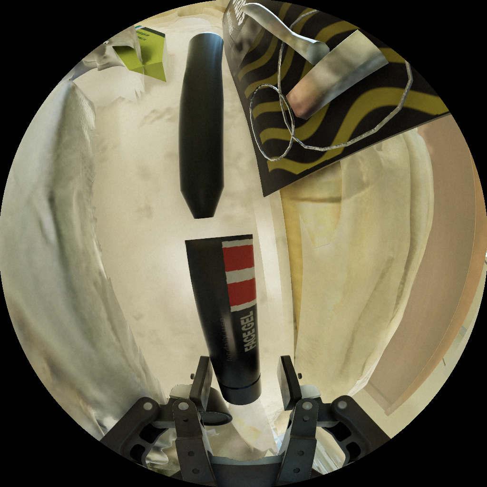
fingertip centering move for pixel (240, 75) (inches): 0.1 left; 7.7 up
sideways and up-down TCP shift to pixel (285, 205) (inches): 1.0 right; 4.2 up
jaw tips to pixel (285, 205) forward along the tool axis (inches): 0.8
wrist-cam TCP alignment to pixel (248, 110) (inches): 0.1 right; 6.6 up
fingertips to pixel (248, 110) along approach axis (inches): 0.4
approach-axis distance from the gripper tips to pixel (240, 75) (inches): 0.2
